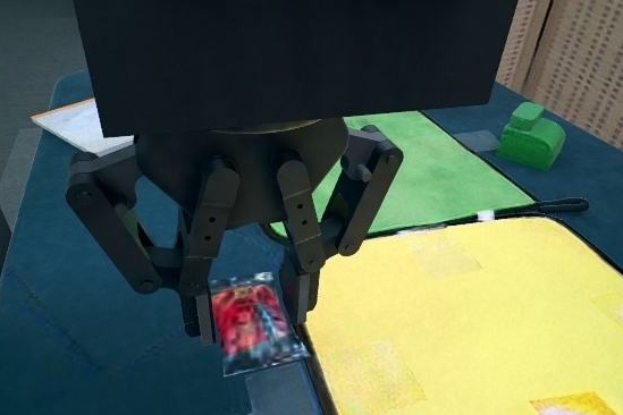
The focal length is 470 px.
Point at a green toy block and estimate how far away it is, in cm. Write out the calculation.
Pixel: (536, 140)
Opposite edges: (524, 164), (543, 106)
Span in the image = sqrt((543 - 524)**2 + (164 - 106)**2) = 61 px
Actual span ~ 7.6 cm
Distance from the camera = focal length * actual span / span in the image = 470 * 7.6 / 61 = 58.6 cm
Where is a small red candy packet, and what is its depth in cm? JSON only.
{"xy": [266, 333], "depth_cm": 23.3}
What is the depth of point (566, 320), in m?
0.359
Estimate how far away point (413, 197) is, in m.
0.491
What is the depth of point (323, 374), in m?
0.311
